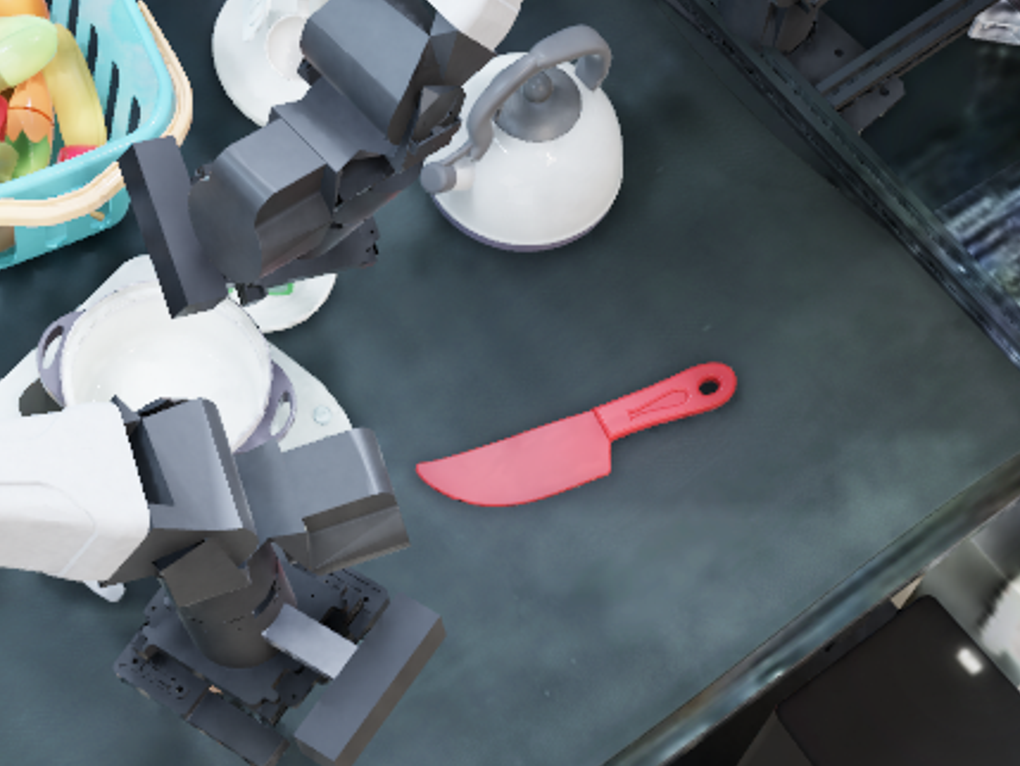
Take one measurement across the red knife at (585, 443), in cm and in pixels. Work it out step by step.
Physical size ~ 18.9 cm
Edge pixels: (444, 494), (734, 391)
Apparent size = sqrt((734 - 444)**2 + (494 - 391)**2) = 308 px
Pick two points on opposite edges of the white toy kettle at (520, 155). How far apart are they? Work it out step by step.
Physical size ~ 11.9 cm
Edge pixels: (507, 55), (533, 252)
Apparent size = sqrt((533 - 507)**2 + (252 - 55)**2) = 199 px
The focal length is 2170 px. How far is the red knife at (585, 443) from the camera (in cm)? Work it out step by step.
Distance from the camera = focal length * physical size / apparent size = 2170 * 18.9 / 308 = 133.2 cm
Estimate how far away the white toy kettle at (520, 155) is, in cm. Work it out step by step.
Distance from the camera = focal length * physical size / apparent size = 2170 * 11.9 / 199 = 129.8 cm
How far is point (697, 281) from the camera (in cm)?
134.2
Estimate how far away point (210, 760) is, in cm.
122.1
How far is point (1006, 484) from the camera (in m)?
1.305
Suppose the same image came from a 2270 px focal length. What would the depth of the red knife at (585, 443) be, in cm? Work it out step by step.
Distance from the camera = focal length * physical size / apparent size = 2270 * 18.9 / 308 = 139.3 cm
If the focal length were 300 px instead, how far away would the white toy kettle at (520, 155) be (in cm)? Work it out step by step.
Distance from the camera = focal length * physical size / apparent size = 300 * 11.9 / 199 = 17.9 cm
